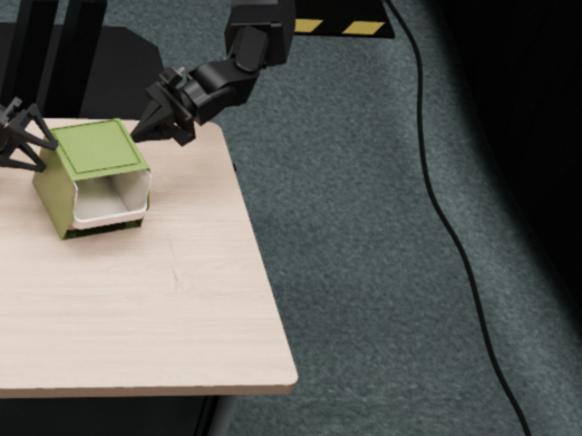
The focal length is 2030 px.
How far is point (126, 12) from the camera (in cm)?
478.5
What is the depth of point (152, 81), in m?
4.24
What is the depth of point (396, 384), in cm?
411.4
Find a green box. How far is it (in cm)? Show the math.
Position in the image: (95, 158)
Endpoints: (82, 123), (101, 233)
Apparent size = sqrt((101 - 82)^2 + (233 - 123)^2) = 112 px
Actual size: about 18.4 cm
Depth = focal length * actual size / apparent size = 2030 * 18.4 / 112 = 333.5 cm
